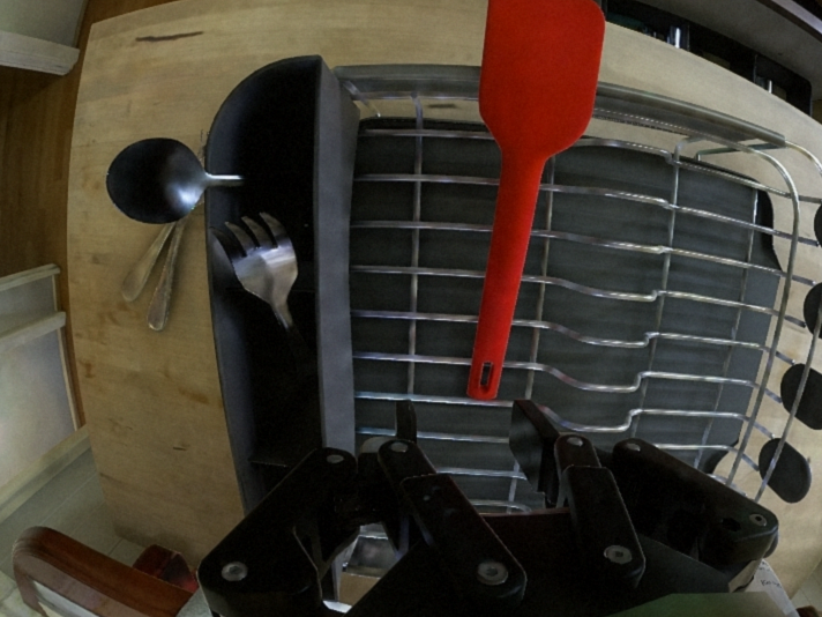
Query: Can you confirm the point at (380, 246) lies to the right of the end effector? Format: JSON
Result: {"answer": false}
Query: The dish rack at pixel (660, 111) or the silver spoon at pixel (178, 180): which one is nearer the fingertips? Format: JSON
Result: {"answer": "silver spoon"}
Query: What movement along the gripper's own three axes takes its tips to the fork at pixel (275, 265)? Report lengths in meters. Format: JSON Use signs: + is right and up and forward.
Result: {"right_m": -0.077, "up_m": 0.060, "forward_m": 0.029}
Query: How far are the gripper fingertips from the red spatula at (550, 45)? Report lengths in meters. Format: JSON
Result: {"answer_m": 0.172}
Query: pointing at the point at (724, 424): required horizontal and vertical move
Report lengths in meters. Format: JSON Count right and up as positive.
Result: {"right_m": 0.275, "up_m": -0.079}
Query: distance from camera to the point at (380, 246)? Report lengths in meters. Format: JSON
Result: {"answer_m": 0.293}
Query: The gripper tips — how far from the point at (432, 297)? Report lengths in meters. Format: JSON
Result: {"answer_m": 0.148}
